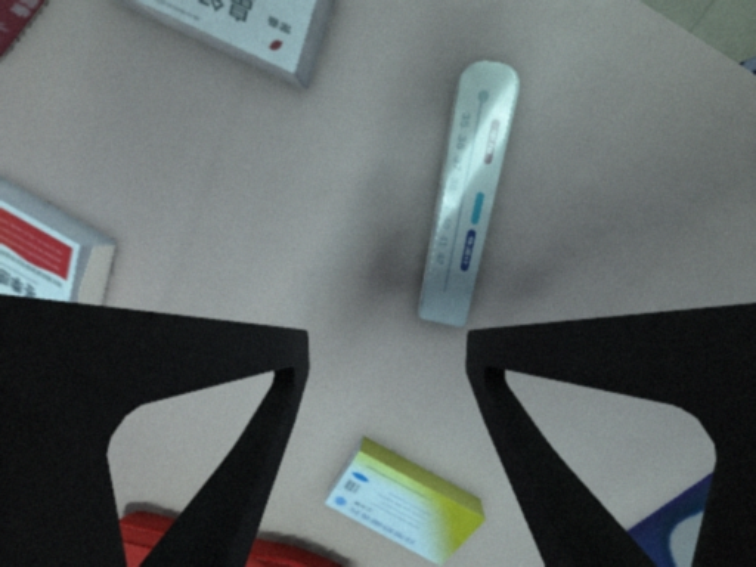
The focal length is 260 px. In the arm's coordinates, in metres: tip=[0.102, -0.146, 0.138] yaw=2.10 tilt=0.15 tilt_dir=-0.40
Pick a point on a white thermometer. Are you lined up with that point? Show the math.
White thermometer: at (458, 247)
Spot straight below the gripper: (399, 284)
Gap right in the image: about 0.034 m
Gap up in the image: about 0.026 m
Image right, in the arm's axes = (cos(yaw), sin(yaw)) = (cos(2.10), sin(2.10)) = (-0.505, 0.863)
Image up, in the arm's axes = (-sin(yaw), cos(yaw)) = (-0.863, -0.505)
Move = gap right * image right + gap up * image up = 0.034 * (-0.505, 0.863) + 0.026 * (-0.863, -0.505) = (-0.040, 0.016) m
New position = tip + move = (0.102, -0.146) + (-0.040, 0.016) = (0.062, -0.130) m
Length of the move = sqrt((-0.040)^2 + 0.016^2) = 0.043 m
Lined up (within 0.02 m)? 0.043 >= 0.02, so no
